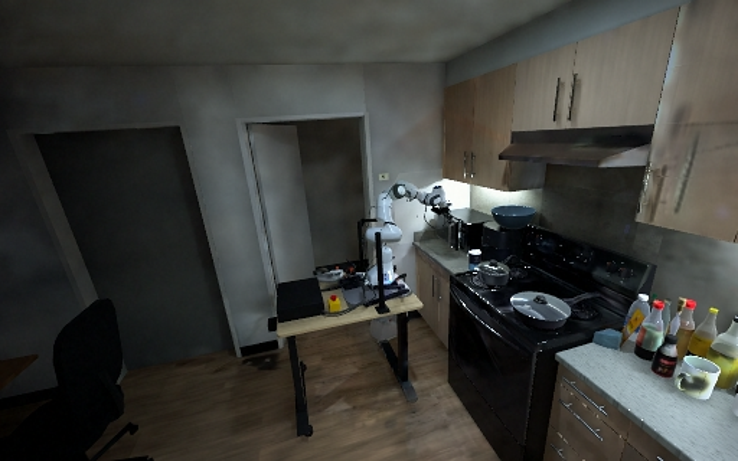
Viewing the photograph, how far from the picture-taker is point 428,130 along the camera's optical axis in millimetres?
2574

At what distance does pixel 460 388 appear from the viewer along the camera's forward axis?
2.080m

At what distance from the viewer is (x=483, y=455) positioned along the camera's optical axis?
1.758m

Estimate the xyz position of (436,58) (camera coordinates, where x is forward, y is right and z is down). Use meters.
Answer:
(2.268, 0.519, -1.333)

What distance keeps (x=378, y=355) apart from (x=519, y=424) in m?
1.327

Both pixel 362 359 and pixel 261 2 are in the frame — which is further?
pixel 362 359

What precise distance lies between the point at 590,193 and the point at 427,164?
128.0 centimetres

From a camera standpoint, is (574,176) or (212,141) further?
(212,141)

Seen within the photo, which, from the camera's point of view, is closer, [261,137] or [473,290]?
[473,290]

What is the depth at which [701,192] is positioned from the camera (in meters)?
1.018

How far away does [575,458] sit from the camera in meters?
1.353

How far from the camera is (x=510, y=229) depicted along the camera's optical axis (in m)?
2.105

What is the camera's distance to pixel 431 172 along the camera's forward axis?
8.837 ft

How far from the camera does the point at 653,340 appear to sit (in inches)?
48.40

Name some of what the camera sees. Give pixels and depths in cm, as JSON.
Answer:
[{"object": "cabinet door", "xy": [616, 75], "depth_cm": 122.1}, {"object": "clear glass lid", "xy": [486, 265], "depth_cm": 186.3}, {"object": "drawer", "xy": [565, 419], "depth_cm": 137.8}, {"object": "oven door", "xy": [499, 362], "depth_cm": 159.0}]

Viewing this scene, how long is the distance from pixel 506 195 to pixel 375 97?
1.327m

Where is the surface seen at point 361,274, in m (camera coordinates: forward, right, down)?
(2.246, -0.061, 0.337)

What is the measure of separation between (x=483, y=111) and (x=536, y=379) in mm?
1677
